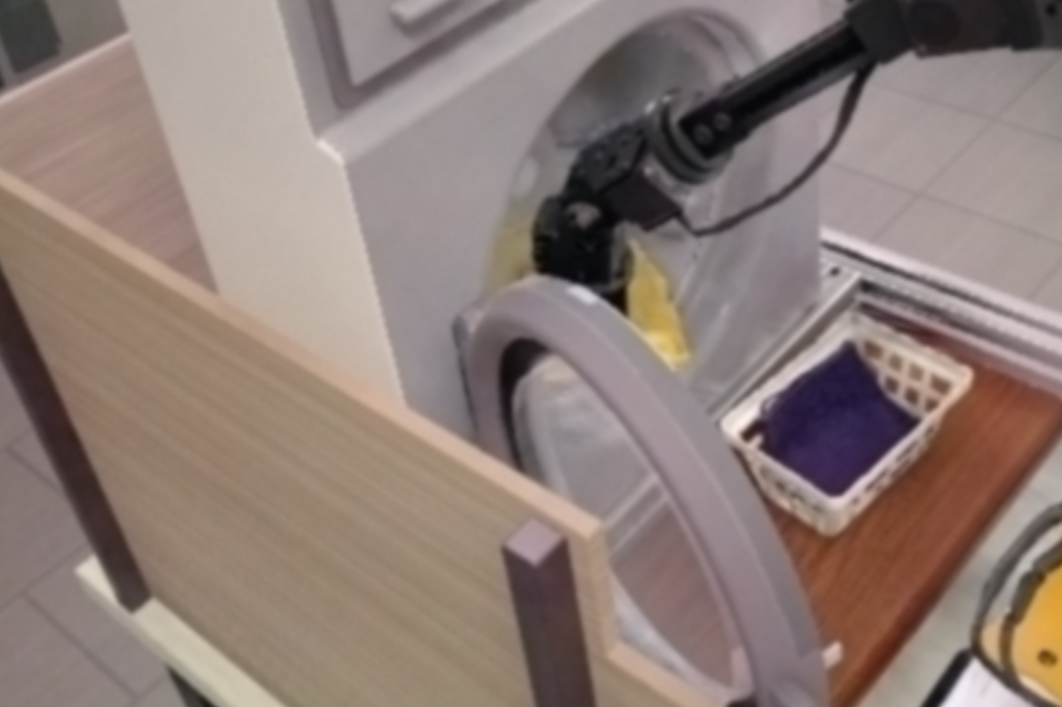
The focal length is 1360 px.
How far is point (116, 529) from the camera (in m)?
1.002
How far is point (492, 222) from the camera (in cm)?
67.6
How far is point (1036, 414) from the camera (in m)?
0.937
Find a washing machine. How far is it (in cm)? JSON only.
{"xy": [284, 150], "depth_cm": 61.7}
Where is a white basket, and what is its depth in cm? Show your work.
Pixel: (879, 334)
Opposite edges: (763, 492), (917, 343)
Apparent span = √((917 - 763)² + (492 - 343)²) = 214 px
True span ≈ 14.5 cm
Depth = focal length · true span / apparent span = 1360 · 14.5 / 214 = 92.1 cm
